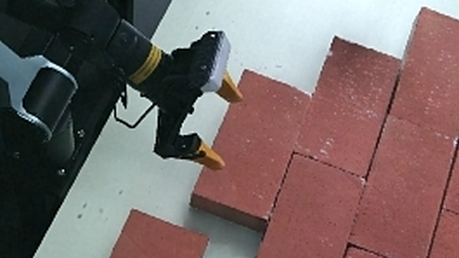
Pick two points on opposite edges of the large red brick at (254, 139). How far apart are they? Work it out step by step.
Actual span ≈ 24.2 cm
Endpoints: (224, 219), (277, 81)
Span in the image = √((277 − 224)² + (219 − 81)²) = 148 px
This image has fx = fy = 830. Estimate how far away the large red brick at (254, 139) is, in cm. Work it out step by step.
Distance from the camera = focal length × actual span / span in the image = 830 × 24.2 / 148 = 135.7 cm
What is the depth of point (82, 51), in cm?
91.6
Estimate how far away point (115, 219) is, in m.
1.226
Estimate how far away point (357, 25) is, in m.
1.461
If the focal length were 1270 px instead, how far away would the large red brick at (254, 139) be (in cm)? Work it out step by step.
Distance from the camera = focal length × actual span / span in the image = 1270 × 24.2 / 148 = 207.7 cm
